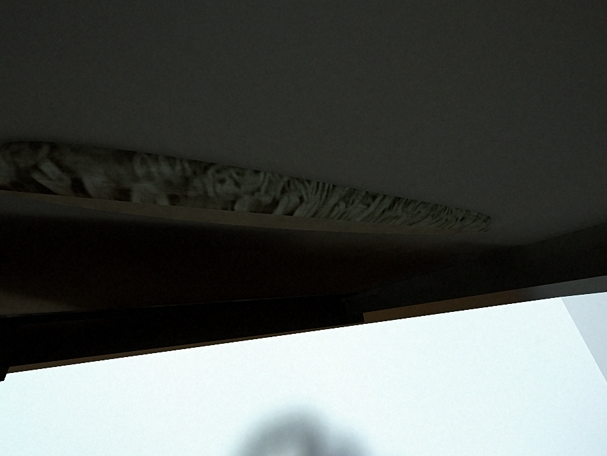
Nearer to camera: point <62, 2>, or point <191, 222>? Point <62, 2>
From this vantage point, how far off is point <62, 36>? Approx. 0.076 m
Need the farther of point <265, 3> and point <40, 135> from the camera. Point <40, 135>
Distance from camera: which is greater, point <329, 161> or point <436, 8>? Point <329, 161>
